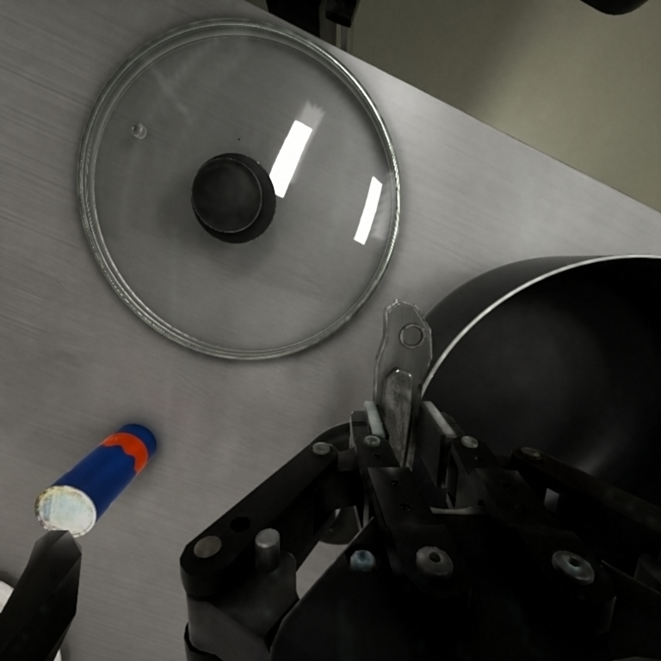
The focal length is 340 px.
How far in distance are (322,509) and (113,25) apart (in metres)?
0.345

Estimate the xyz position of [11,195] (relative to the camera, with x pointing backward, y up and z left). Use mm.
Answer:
(-270, 106, 251)

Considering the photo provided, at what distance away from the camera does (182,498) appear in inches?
13.00

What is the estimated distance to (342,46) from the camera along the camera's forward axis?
1.040 ft

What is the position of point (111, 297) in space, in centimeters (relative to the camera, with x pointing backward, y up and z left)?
(-28.8, 2.8, 18.4)

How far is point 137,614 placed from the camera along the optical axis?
359 mm

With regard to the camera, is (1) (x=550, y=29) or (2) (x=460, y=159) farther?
(1) (x=550, y=29)

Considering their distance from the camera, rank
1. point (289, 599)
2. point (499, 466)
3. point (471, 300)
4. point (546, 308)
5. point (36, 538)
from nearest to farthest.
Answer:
point (289, 599) → point (499, 466) → point (471, 300) → point (546, 308) → point (36, 538)

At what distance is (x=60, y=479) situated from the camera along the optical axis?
235 mm

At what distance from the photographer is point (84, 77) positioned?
25.3cm

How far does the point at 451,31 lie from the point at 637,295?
46.43 inches

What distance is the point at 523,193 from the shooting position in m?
0.275

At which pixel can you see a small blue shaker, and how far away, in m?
(95, 491), 0.237 m

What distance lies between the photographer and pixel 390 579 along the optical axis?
0.229ft

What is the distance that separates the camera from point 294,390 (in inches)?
12.13

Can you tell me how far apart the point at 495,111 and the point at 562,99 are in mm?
213

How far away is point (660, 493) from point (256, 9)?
0.480 metres

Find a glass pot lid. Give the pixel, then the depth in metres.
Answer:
(241, 208), 0.220 metres

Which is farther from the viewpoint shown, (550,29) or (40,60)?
(550,29)
